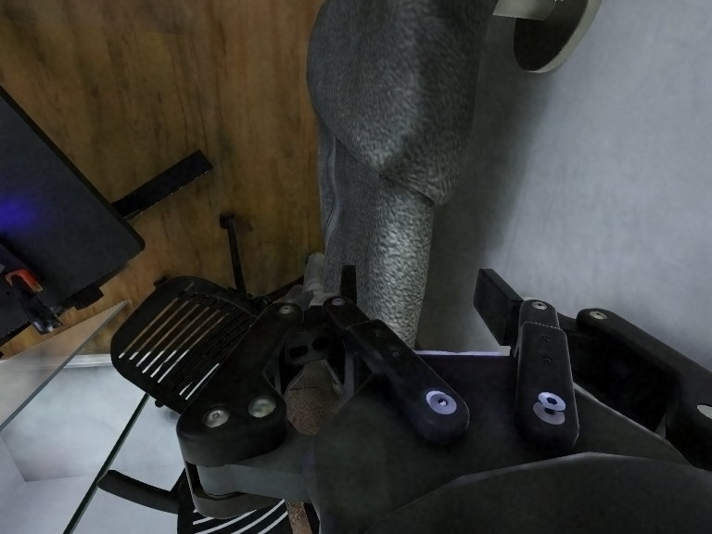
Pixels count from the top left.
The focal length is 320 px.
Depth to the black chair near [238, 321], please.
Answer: Roughly 36.4 inches.
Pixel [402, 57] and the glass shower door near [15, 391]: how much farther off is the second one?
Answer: Roughly 31.2 inches.
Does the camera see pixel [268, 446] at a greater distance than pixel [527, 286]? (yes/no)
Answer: No.
